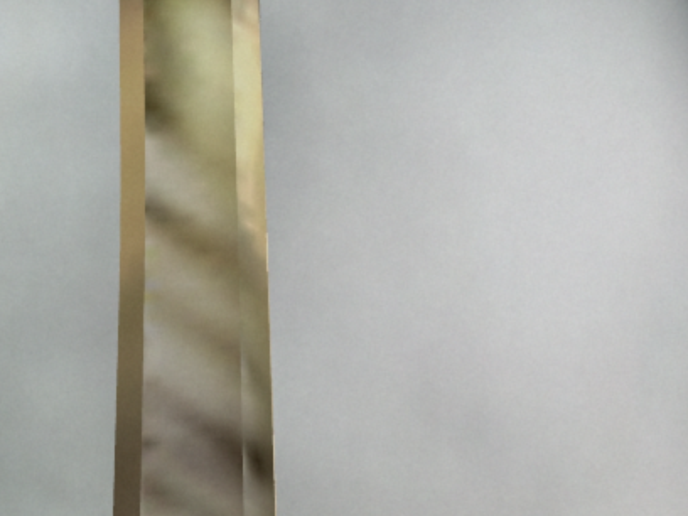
### So how far away from us is pixel (29, 7) in this picture?
From where the picture was taken, pixel (29, 7) is about 185 millimeters away.

### Measure how far pixel (373, 206) and pixel (427, 370) are from each other.
Straight-line distance, pixel (373, 206) to pixel (427, 370): 18 millimeters.

### Say the depth of pixel (574, 510).
Measured from the camera, pixel (574, 510) is 180 millimeters away.

### dist pixel (37, 466) to pixel (574, 510)?
The 3D distance between pixel (37, 466) and pixel (574, 510) comes to 55 millimeters.

### please estimate depth for pixel (73, 162)
The photo places pixel (73, 162) at a depth of 182 millimeters.

### Calculate the distance from pixel (73, 162) to pixel (29, 7).
Pixel (73, 162) and pixel (29, 7) are 17 millimeters apart.

### depth of pixel (427, 370)
The camera's distance to pixel (427, 370) comes out to 181 millimeters.

